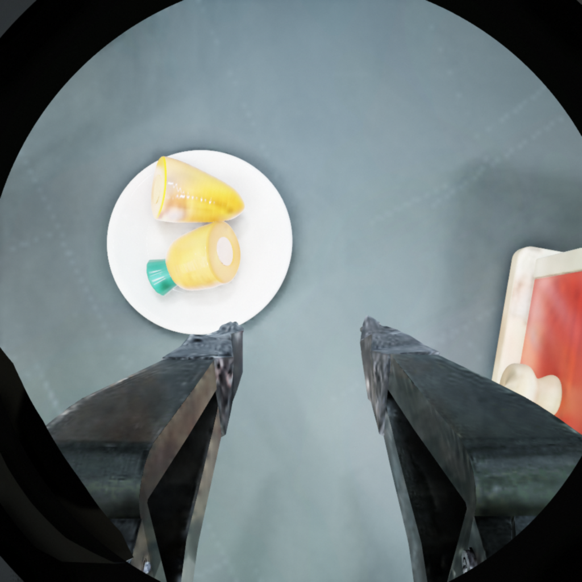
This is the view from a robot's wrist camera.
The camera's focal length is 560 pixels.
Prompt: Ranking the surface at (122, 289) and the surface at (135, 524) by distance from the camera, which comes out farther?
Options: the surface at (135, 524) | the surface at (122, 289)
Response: the surface at (122, 289)

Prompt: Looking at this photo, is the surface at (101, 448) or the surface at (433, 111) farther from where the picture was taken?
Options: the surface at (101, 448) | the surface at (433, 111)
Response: the surface at (433, 111)

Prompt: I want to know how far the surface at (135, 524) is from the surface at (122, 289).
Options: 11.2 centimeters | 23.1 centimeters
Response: 23.1 centimeters

